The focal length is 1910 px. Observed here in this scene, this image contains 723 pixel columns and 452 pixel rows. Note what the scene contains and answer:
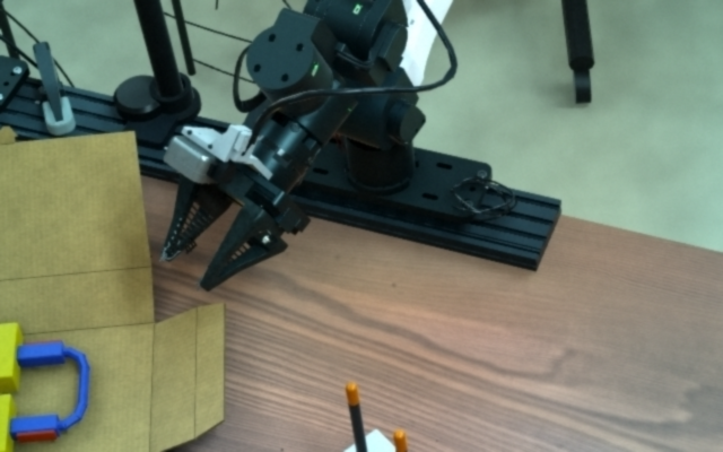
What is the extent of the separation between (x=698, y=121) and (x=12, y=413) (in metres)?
1.528

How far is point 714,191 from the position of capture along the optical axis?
111.53 inches

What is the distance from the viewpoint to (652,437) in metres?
1.624

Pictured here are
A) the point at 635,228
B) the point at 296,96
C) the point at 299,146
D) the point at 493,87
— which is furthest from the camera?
the point at 493,87

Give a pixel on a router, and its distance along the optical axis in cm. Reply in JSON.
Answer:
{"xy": [381, 445], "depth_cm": 161.2}

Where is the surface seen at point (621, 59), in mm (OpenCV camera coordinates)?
(414, -265, 3029)

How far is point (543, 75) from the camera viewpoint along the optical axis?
302.2cm

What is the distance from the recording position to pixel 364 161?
68.83 inches

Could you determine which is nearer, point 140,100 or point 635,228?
point 140,100

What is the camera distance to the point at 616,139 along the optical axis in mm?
2919

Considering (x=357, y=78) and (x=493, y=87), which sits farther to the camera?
(x=493, y=87)

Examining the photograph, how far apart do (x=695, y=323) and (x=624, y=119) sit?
1.277 m

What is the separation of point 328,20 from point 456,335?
31.2 centimetres

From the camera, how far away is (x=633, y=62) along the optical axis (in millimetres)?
3022

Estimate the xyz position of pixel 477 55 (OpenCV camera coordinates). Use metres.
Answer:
(0.186, -0.273, 3.064)

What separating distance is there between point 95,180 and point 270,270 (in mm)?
186

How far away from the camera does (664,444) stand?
161.8 centimetres

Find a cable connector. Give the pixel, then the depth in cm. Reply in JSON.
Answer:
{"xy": [40, 354], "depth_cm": 171.5}

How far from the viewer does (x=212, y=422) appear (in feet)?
5.375
